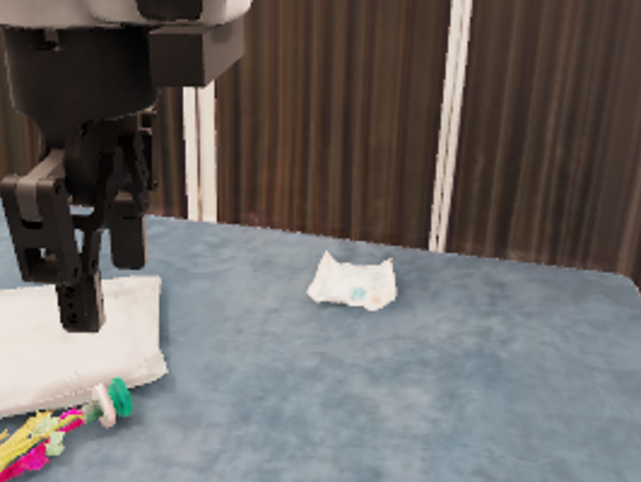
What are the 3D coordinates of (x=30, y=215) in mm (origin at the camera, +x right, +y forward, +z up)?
(-133, 269, 16)

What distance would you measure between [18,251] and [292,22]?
0.760 metres

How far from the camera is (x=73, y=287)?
0.316 meters

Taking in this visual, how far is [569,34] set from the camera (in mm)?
807

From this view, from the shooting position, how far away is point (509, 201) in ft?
3.285

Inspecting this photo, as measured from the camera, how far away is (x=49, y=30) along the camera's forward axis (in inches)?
10.21

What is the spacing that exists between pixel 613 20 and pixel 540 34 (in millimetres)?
116

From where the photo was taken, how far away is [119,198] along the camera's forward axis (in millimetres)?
375

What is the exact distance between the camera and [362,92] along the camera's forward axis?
1005 mm

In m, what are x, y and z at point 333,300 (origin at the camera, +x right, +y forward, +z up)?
(0.019, 0.723, -0.060)

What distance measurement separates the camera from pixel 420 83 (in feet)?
3.303

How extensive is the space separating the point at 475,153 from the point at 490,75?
148 mm

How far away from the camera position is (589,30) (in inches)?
30.78

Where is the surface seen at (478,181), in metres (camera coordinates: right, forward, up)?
(0.296, 1.042, 0.121)

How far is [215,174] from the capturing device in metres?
1.049
